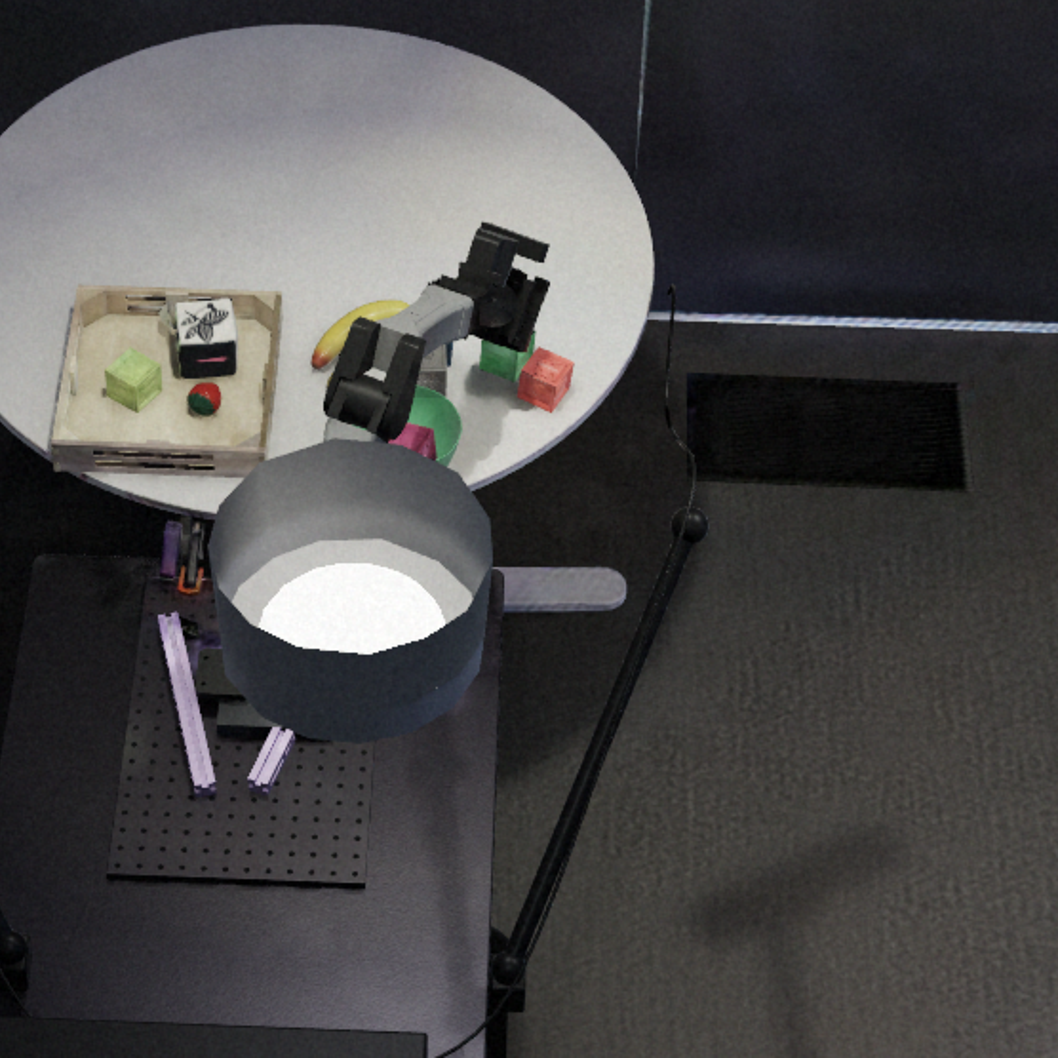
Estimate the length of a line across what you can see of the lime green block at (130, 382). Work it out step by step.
True size ≈ 7.7 cm
Opposite edges: (114, 399), (153, 359)
Size in the image = √((153 - 114)² + (399 - 359)²) = 56 px
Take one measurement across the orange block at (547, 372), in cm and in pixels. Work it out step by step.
True size ≈ 7.5 cm
Opposite edges: (533, 405), (556, 354)
Size in the image = √((556 - 533)² + (405 - 354)²) = 56 px
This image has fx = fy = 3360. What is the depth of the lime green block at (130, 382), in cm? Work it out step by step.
Distance = focal length · true size / size in the image = 3360 · 7.7 / 56 = 462.0 cm
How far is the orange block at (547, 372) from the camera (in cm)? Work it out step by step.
Distance = focal length · true size / size in the image = 3360 · 7.5 / 56 = 450.0 cm
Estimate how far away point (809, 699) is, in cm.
508.2
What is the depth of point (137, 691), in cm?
410.1
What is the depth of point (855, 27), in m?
5.205
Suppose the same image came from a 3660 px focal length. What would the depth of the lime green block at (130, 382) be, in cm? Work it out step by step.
Distance = focal length · true size / size in the image = 3660 · 7.7 / 56 = 503.2 cm
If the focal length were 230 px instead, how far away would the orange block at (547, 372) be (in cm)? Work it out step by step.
Distance = focal length · true size / size in the image = 230 · 7.5 / 56 = 30.8 cm
